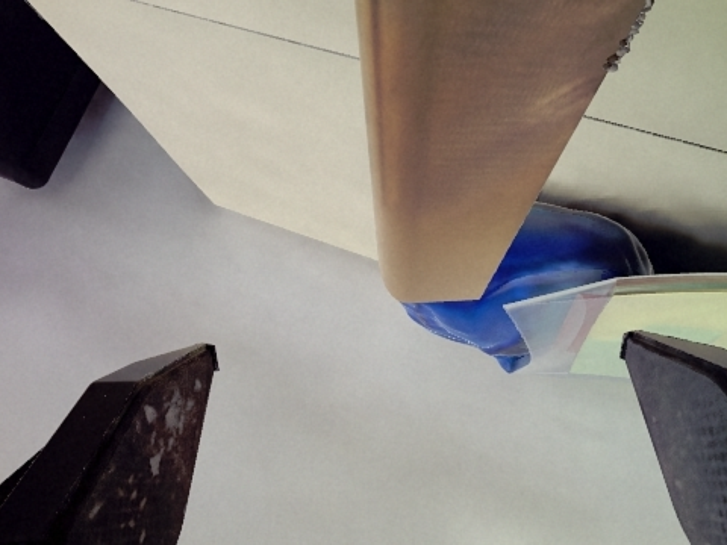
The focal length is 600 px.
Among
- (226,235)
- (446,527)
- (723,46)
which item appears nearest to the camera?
(723,46)

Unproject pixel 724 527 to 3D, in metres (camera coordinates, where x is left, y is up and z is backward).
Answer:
(-0.045, -0.032, -0.073)

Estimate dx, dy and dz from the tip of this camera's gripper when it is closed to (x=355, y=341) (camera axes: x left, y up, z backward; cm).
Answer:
(1.9, -6.7, -62.0)

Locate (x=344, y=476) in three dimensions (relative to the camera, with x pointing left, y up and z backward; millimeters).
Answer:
(21, -231, -678)

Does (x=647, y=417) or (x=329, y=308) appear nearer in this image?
(x=647, y=417)

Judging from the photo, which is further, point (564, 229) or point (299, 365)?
point (299, 365)

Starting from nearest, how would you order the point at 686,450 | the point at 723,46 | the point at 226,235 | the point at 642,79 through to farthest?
1. the point at 686,450
2. the point at 723,46
3. the point at 642,79
4. the point at 226,235

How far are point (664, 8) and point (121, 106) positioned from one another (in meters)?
0.835

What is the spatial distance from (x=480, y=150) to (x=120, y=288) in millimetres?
799

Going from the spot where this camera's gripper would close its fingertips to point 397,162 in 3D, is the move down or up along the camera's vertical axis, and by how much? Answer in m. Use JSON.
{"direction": "up", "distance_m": 0.032}

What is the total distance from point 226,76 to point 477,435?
0.457 m

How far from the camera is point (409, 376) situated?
702 mm

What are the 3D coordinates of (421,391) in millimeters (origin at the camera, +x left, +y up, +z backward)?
(-68, -138, -694)

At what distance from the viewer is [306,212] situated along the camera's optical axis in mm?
679

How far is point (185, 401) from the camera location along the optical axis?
9.2cm

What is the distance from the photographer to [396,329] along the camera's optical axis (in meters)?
0.723

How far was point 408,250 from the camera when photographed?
12.3cm

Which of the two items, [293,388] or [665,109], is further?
[293,388]

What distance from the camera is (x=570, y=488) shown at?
2.083ft

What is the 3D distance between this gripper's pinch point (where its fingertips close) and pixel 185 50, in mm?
400

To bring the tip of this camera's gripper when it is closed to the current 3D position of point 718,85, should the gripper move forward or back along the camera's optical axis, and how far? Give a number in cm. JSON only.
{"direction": "forward", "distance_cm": 15.6}

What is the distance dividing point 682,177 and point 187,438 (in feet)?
1.082

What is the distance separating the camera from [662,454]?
0.090m

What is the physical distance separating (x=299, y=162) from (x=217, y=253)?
29.2 centimetres

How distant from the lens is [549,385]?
0.673 m

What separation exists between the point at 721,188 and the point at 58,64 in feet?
2.629

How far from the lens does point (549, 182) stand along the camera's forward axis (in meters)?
0.400
